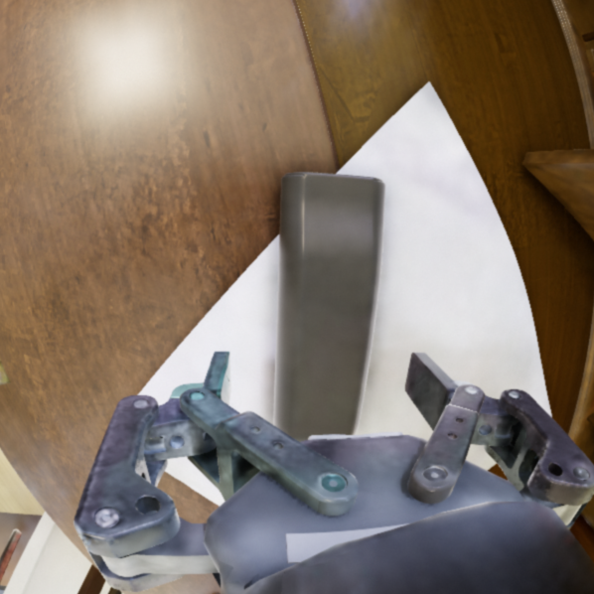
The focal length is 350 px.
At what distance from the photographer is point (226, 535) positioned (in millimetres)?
59

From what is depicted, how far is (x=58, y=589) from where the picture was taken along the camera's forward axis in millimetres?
669

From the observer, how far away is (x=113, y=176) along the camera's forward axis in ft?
0.555

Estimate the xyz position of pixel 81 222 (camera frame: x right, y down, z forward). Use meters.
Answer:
(-0.125, -0.045, 0.174)

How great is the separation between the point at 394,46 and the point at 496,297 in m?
0.171

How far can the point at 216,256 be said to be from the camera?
18.8cm

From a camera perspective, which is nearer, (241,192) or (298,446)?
(298,446)

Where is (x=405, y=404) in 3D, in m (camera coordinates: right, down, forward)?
(0.075, 0.073, 0.224)

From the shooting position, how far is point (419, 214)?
0.189 meters

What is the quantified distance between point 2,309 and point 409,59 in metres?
0.310

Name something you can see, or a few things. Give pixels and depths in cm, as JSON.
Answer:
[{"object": "dark elongated block", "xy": [316, 385], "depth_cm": 18.5}]

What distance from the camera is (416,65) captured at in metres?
0.167

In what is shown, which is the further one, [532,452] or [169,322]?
[169,322]

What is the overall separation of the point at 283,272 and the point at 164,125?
104 mm

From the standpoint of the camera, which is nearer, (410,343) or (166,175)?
(166,175)

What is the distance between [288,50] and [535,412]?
20.5 centimetres

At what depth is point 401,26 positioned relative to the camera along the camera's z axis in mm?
159

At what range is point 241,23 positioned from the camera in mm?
151
